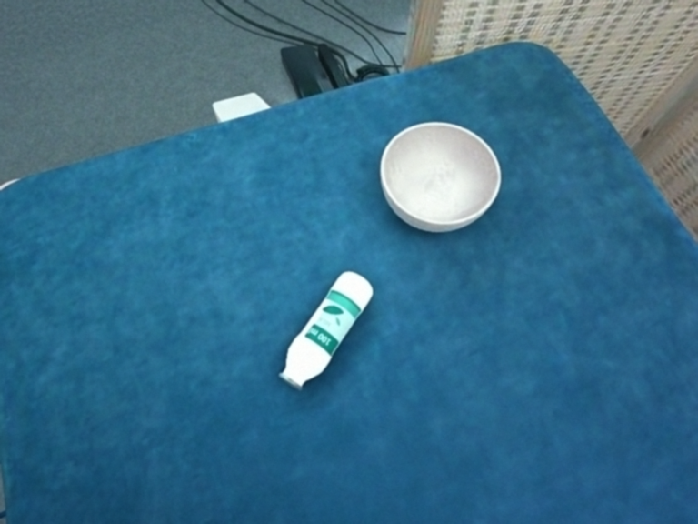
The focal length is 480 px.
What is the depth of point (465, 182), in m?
0.516
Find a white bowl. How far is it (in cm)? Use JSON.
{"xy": [455, 166], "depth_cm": 52.1}
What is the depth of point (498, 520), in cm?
40.6
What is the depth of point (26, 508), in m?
0.404
